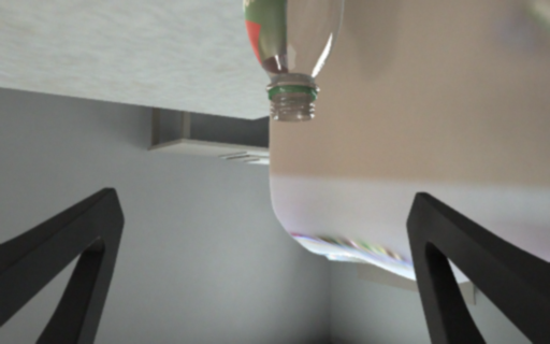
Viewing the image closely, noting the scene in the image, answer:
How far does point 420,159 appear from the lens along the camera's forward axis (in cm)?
22.9

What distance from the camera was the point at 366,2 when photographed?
26.6 cm

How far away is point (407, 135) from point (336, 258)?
0.437ft

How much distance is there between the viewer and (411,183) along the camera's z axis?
0.768 ft

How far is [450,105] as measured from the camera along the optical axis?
0.722 feet

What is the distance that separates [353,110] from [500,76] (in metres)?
0.091

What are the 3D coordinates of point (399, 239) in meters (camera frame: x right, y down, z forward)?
(0.080, 0.044, 0.248)

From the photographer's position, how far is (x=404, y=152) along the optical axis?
238mm

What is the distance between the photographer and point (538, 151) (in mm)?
201

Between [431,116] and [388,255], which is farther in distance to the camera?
[388,255]

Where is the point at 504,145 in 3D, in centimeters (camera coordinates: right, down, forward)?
(12.3, -1.4, 20.5)

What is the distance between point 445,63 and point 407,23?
0.038 metres

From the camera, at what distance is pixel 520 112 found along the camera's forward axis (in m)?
0.206

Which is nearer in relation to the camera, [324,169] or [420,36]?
[420,36]

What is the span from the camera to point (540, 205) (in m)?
0.200

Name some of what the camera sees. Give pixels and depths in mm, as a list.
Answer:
- clear plastic bottle (271, 24): 214 mm

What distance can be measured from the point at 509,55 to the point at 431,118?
52mm

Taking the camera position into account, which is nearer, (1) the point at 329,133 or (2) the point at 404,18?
(2) the point at 404,18
